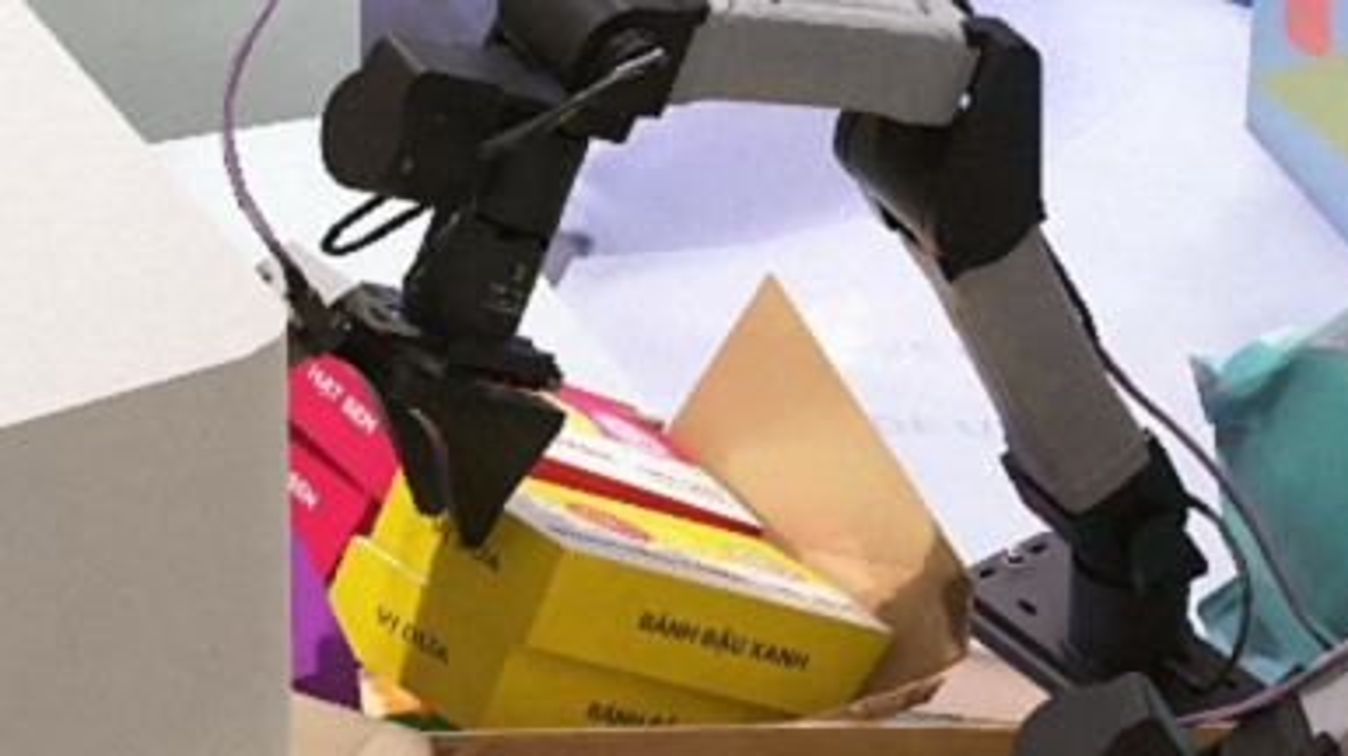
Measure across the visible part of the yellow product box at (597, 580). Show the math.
Real size ~ 25.4 cm
Opposite edges: (376, 521), (878, 655)
Apparent size = sqrt((878 - 376)**2 + (655 - 521)**2) = 520 px
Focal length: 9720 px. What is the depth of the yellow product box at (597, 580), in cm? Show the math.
Depth = focal length * real size / apparent size = 9720 * 25.4 / 520 = 474.8 cm
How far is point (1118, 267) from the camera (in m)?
5.80
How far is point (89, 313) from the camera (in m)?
3.85
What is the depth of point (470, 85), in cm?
448.4
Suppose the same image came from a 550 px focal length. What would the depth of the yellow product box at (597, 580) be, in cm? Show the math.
Depth = focal length * real size / apparent size = 550 * 25.4 / 520 = 26.9 cm
